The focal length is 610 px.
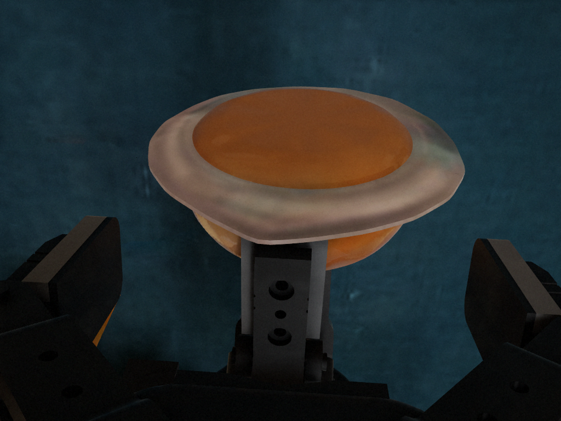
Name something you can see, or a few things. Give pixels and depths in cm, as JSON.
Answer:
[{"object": "orange rounded dome", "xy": [221, 147], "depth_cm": 16.4}]

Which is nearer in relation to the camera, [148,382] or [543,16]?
[148,382]

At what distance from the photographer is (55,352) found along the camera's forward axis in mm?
81

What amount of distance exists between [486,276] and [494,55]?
27.0 centimetres

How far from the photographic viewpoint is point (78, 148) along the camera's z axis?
1.367 ft

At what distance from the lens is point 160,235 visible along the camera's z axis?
1.487ft

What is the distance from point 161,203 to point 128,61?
4.14 inches

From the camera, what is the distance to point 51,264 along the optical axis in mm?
118

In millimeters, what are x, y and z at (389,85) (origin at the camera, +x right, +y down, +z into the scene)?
(68, -78, 380)

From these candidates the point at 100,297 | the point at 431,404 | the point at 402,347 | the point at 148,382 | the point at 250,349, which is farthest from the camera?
the point at 431,404

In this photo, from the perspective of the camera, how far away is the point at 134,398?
0.239 ft

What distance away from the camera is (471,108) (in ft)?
1.263

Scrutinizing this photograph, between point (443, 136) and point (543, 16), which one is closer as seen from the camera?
point (443, 136)

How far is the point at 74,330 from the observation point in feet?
0.283

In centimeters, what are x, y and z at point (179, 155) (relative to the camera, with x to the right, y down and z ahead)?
(-2.8, -1.5, 16.8)

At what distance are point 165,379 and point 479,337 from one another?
0.630ft

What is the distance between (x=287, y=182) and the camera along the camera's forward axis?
0.154 meters

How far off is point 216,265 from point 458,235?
182 mm
